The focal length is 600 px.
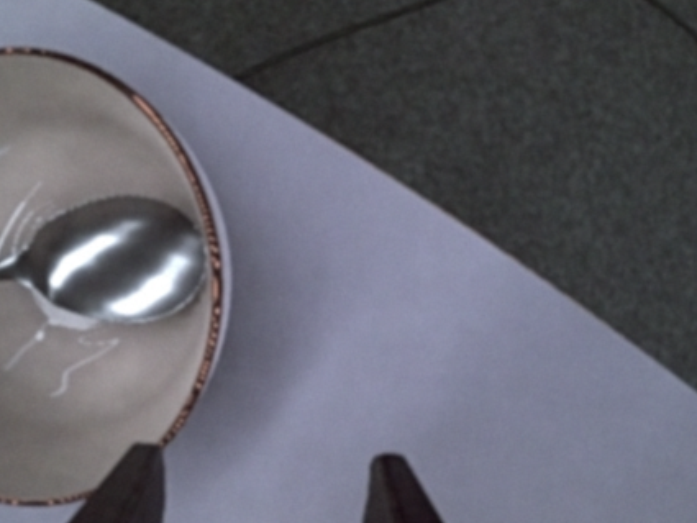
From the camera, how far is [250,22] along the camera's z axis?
82.0 centimetres

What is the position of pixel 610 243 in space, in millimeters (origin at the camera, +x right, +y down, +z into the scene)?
(398, -26, 848)

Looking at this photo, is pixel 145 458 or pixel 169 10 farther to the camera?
pixel 169 10

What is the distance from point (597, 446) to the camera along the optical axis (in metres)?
0.191

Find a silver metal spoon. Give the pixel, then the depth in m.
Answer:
[130,240], 0.159 m

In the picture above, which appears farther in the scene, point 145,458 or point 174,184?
point 174,184

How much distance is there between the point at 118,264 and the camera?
160mm

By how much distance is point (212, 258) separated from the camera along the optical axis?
0.121 m

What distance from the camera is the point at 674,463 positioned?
7.55 inches

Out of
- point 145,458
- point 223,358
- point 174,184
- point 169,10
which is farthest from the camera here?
point 169,10

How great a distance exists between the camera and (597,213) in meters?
0.845

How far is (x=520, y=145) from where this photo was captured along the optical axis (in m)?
0.838

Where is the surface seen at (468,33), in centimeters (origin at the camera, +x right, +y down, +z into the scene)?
(18.4, -33.2, 82.9)

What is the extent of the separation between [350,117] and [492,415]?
689 millimetres

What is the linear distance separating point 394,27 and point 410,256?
725mm

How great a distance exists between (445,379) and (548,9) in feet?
2.678

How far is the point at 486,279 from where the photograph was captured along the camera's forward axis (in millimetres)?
188

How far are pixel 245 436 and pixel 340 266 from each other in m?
0.064
